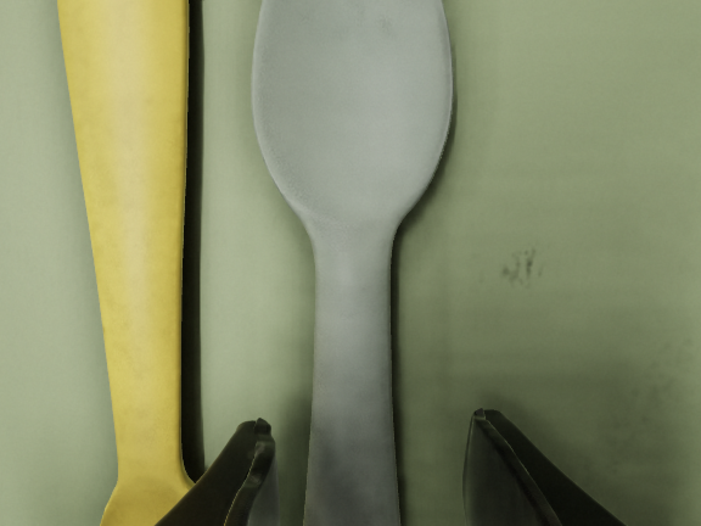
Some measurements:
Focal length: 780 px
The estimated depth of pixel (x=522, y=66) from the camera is 13.4 centimeters.
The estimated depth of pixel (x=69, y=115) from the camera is 13.4 centimeters.
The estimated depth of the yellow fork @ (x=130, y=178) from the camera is 12.5 centimeters.
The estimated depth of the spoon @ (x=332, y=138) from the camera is 13.1 centimeters.
